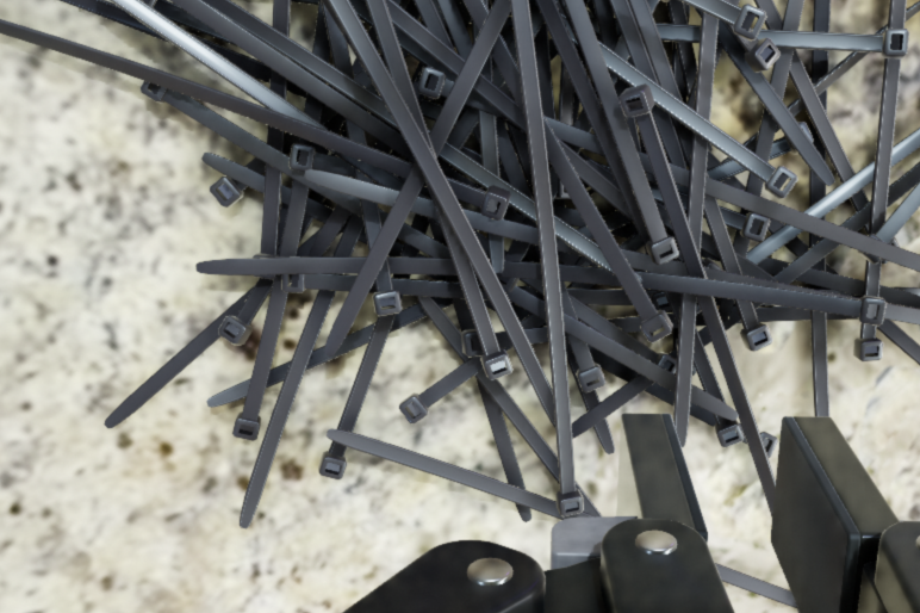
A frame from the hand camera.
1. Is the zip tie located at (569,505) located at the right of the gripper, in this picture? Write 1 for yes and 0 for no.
0
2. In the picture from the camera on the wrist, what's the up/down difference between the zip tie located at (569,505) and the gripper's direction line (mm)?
Down 80 mm.
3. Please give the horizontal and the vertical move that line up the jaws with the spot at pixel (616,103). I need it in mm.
Left 5 mm / up 38 mm.
